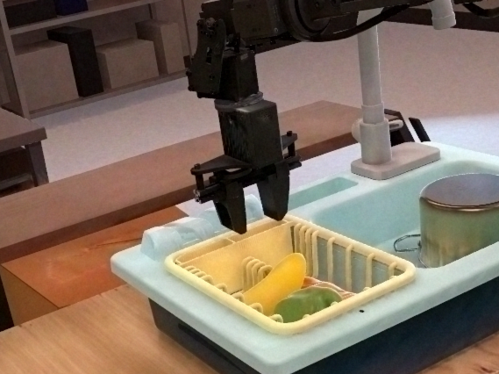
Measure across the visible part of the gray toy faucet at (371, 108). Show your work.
Actual size ≈ 10.6 cm
Endpoints: (358, 58), (386, 162)
Size in the image = √((386 - 358)² + (162 - 58)²) = 108 px
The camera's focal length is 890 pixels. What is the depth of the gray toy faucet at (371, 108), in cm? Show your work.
Distance from the camera = focal length × actual size / size in the image = 890 × 10.6 / 108 = 87.4 cm
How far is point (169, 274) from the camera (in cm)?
74.2
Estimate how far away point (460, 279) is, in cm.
66.4
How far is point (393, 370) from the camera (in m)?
0.682
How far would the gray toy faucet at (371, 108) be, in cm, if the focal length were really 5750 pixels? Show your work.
Distance from the camera = focal length × actual size / size in the image = 5750 × 10.6 / 108 = 564.4 cm
